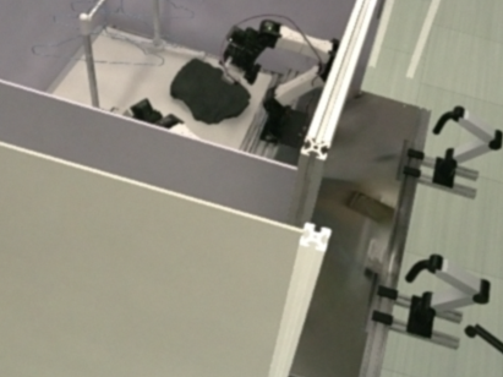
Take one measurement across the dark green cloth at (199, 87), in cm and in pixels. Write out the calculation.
True size ~ 28.3 cm
Opposite edges: (178, 71), (237, 116)
Size in the image = sqrt((237 - 178)**2 + (116 - 71)**2) = 74 px
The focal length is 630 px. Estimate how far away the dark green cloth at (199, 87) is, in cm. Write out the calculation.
Depth = focal length * true size / size in the image = 630 * 28.3 / 74 = 240.9 cm
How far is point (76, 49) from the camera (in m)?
2.423
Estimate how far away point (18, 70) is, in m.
2.068
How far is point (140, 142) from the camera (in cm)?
111.2
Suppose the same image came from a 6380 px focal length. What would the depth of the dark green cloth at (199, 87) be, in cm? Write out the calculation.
Depth = focal length * true size / size in the image = 6380 * 28.3 / 74 = 2439.9 cm
